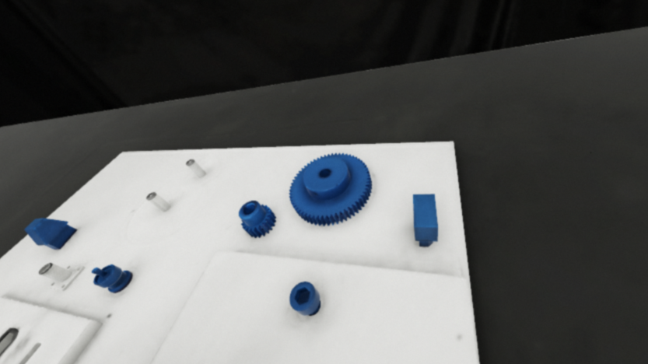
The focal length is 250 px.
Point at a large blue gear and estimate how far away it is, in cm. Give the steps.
Pixel: (340, 182)
Opposite edges: (294, 208), (368, 170)
Span in the image = √((368 − 294)² + (208 − 170)²) = 83 px
Actual span ≈ 6.0 cm
Depth = focal length × actual span / span in the image = 250 × 6.0 / 83 = 18.1 cm
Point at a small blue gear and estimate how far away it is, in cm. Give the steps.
Pixel: (262, 221)
Opposite edges: (243, 205), (269, 230)
Span in the image = √((269 − 243)² + (230 − 205)²) = 36 px
Actual span ≈ 2.6 cm
Depth = focal length × actual span / span in the image = 250 × 2.6 / 36 = 18.1 cm
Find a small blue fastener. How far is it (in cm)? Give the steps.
Pixel: (307, 299)
Opposite edges: (289, 298), (319, 298)
Span in the image = 319 − 289 = 30 px
Actual span ≈ 1.4 cm
Depth = focal length × actual span / span in the image = 250 × 1.4 / 30 = 11.7 cm
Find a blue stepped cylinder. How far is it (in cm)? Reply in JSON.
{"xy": [117, 285], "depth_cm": 17.1}
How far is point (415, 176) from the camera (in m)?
0.19
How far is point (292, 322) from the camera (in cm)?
12.4
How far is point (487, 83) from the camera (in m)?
0.26
